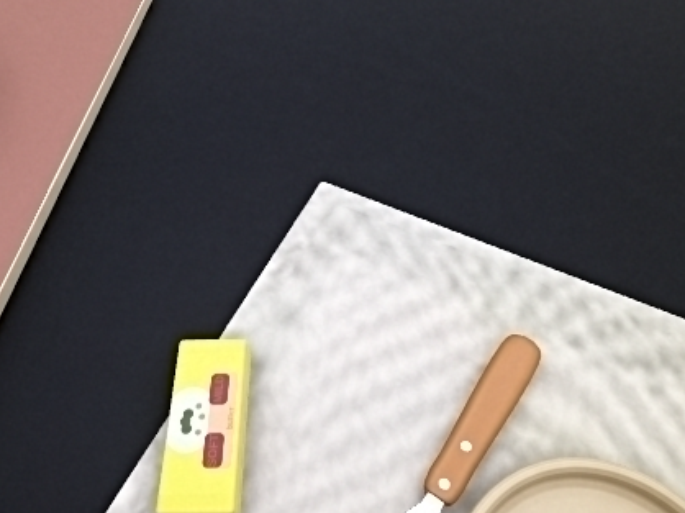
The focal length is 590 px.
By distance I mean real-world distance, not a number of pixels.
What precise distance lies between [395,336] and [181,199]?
160 millimetres

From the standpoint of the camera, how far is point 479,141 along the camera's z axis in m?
0.391

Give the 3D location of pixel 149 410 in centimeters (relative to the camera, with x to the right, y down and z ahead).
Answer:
(-9.6, 7.7, 29.3)

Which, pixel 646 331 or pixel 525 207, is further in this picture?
pixel 525 207

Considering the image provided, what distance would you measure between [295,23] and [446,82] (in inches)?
5.16

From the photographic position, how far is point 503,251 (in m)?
0.341

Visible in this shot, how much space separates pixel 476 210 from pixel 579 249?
0.207 ft

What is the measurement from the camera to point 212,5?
0.475 meters

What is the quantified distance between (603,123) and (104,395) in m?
0.352

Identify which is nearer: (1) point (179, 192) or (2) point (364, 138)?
(1) point (179, 192)

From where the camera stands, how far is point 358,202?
0.360 metres

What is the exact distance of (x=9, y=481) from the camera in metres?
0.275

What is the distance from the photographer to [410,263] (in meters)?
0.336

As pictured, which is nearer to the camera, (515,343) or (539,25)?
(515,343)

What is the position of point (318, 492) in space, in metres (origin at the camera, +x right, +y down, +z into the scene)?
(-0.011, 0.107, 0.269)

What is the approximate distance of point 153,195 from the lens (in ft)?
1.206

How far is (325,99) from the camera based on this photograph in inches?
16.32
